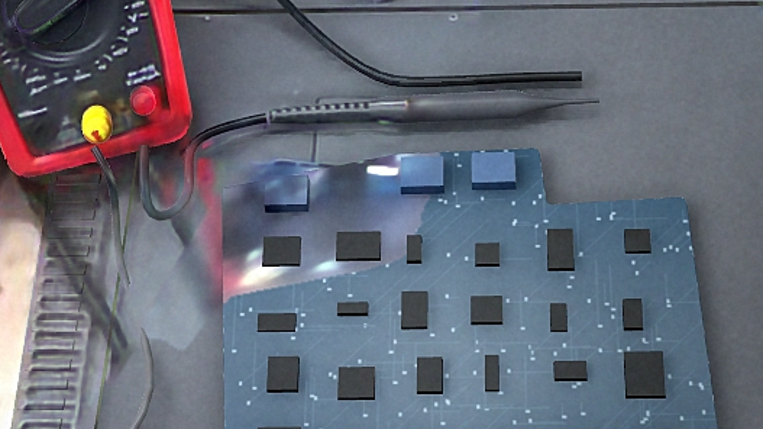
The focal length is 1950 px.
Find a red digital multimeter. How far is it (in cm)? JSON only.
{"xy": [19, 2], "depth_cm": 64.5}
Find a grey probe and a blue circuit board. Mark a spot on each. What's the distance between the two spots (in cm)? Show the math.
Grey probe: pixel (453, 112), depth ≈ 66.8 cm
Blue circuit board: pixel (533, 367), depth ≈ 62.3 cm
Difference across the image ≈ 8.5 cm
Depth difference = 66.8 - 62.3 = 4.5 cm
Distance = √(difference across the image² + depth difference²) = √(8.5² + 4.5²) = 9.6 cm
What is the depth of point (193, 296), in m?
0.65
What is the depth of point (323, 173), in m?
0.67
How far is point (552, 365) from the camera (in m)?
0.62
